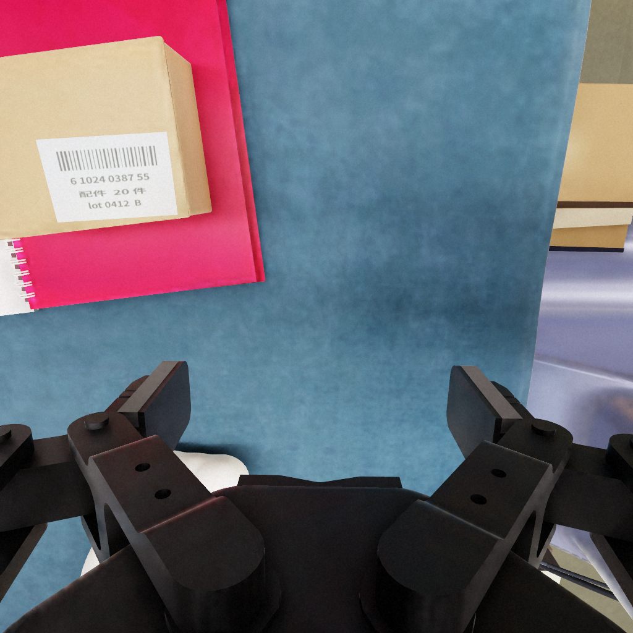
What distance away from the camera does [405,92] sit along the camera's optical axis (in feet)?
0.968

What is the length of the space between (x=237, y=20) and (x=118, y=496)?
30.3 cm

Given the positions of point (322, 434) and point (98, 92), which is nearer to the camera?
point (98, 92)

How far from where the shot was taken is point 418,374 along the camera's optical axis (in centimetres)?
34.9

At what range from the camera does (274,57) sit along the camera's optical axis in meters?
0.290

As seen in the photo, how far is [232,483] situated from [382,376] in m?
0.135

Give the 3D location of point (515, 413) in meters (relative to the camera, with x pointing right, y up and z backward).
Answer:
(0.049, -0.024, -0.111)

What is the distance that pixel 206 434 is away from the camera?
363 millimetres

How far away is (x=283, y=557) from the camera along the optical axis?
6.7 centimetres

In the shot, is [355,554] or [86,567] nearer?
[355,554]

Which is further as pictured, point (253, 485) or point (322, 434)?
point (322, 434)

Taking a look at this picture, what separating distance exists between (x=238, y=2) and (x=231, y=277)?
0.568ft

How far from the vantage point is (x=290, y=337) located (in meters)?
0.341

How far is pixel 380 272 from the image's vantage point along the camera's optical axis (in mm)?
327

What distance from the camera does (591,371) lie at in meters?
0.510

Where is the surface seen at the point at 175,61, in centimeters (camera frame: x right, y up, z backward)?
(-7.7, 14.0, -24.7)

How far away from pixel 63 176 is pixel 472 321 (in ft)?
0.921
